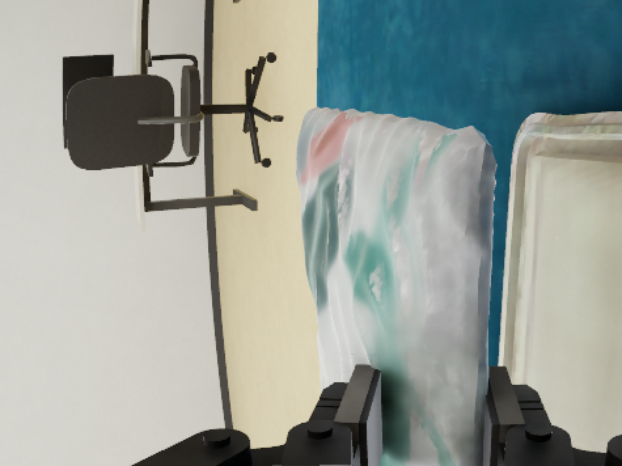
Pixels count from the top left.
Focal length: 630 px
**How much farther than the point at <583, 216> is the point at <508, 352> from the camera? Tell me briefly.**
by 56 mm

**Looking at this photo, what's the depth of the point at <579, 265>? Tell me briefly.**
It's about 223 mm away.

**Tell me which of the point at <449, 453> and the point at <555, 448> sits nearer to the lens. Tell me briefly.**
The point at <555, 448>, by the look of it.

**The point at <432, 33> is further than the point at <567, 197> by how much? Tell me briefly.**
Estimated 101 mm.

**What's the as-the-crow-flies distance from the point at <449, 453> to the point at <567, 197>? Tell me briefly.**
Best guess: 136 mm.

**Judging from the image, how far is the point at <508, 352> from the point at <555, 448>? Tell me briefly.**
I get 184 mm.

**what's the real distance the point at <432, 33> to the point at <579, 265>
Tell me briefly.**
roughly 166 mm

